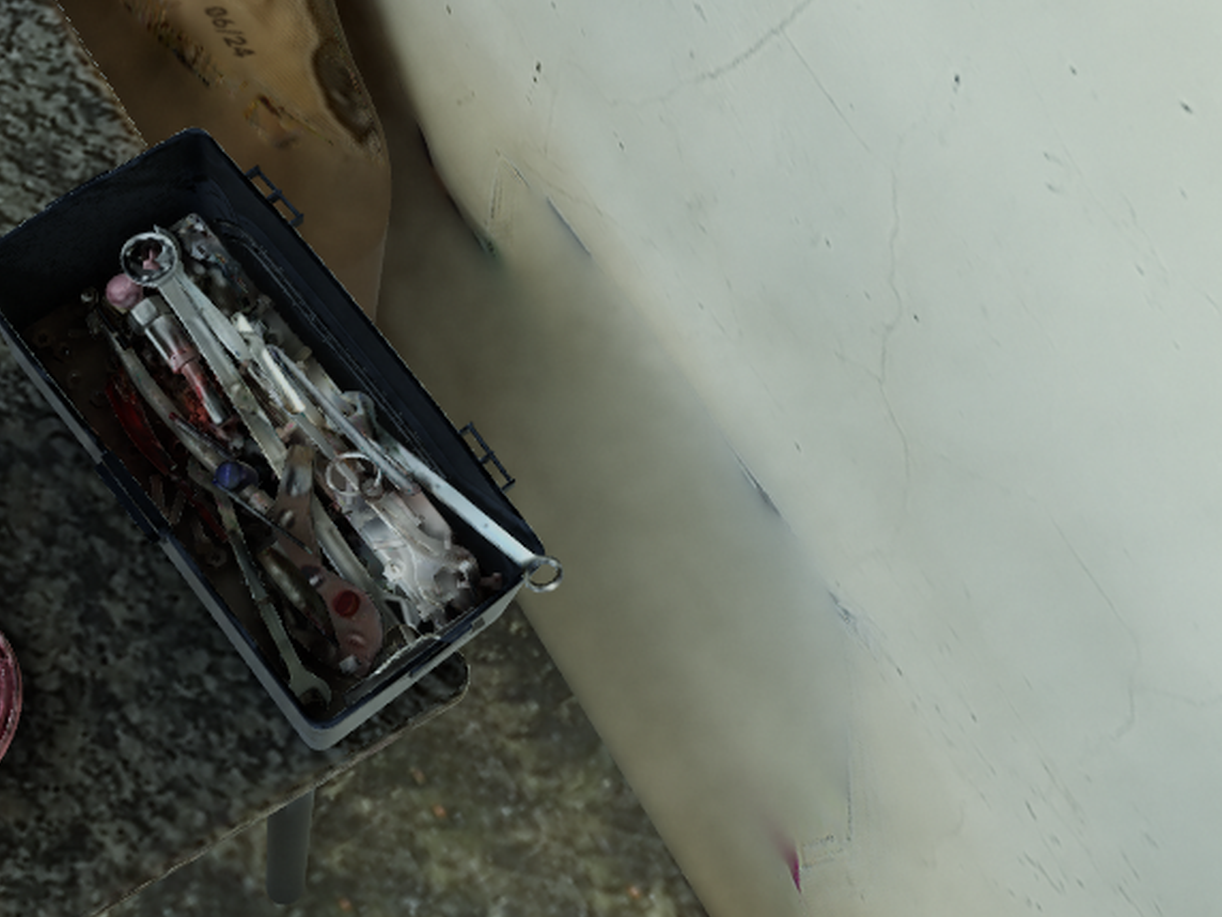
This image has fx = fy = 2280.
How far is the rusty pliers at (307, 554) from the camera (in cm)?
120.7
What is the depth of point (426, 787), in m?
1.931
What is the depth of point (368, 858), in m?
1.900
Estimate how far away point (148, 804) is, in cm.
117.3
